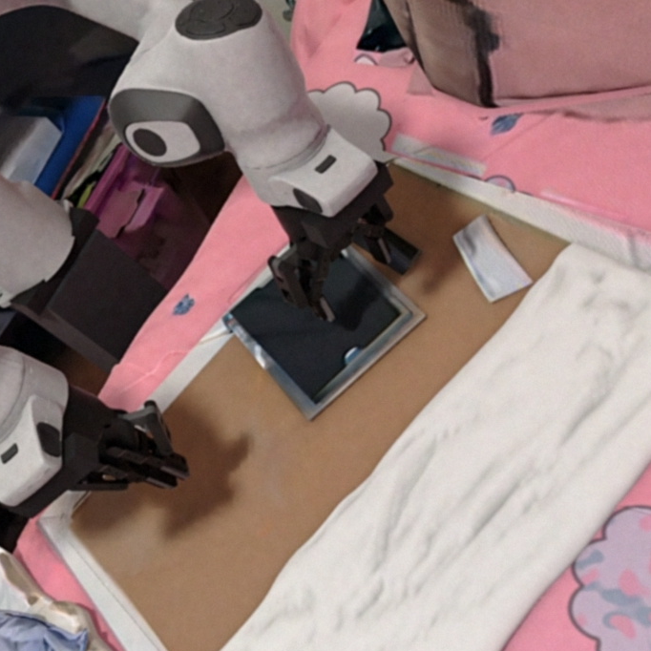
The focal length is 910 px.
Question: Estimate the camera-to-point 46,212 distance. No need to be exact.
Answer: 133 cm

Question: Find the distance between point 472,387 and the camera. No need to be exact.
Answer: 89 cm

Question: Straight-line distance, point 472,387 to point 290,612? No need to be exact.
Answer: 28 cm

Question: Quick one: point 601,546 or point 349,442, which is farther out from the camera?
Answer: point 349,442

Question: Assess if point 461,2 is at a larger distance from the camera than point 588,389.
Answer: yes

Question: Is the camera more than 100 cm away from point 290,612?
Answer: no

